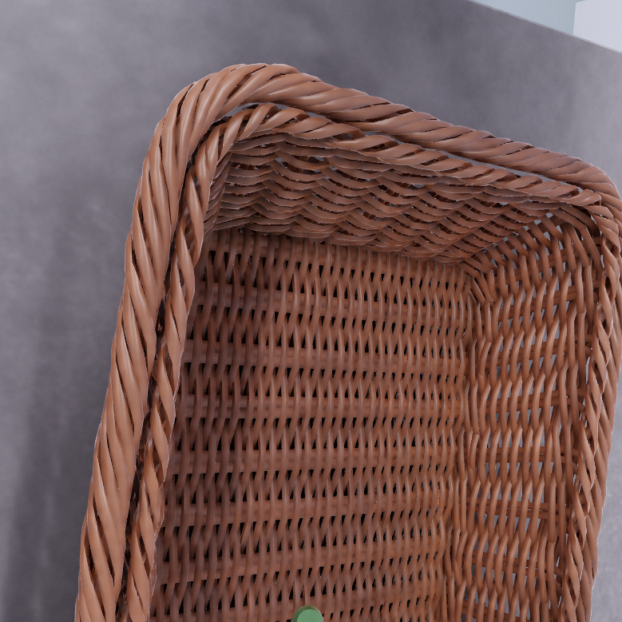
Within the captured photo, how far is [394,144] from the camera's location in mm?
227

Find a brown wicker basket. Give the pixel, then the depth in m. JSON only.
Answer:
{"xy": [198, 225], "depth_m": 0.191}

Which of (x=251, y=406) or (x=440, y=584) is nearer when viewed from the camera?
(x=251, y=406)

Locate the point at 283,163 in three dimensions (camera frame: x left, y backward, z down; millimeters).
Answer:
(8, -234, -44)

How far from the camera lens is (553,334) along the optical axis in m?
0.301

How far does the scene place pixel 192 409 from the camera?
0.256 meters

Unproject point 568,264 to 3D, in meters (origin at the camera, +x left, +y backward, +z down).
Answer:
(-0.097, -0.297, -0.017)

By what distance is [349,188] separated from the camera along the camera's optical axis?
249mm

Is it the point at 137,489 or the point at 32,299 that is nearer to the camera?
the point at 137,489

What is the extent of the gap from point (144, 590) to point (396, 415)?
0.133m

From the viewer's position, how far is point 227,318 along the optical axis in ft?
0.855

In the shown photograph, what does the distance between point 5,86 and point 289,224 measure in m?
0.097

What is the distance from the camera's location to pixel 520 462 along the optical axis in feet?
1.023

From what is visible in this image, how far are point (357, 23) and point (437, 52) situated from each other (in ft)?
0.132

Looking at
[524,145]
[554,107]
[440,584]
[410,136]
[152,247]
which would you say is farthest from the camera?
[554,107]

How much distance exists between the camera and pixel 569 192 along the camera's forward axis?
0.275 metres

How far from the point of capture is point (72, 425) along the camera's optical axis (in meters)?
0.247

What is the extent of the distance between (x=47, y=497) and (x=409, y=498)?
0.449 feet
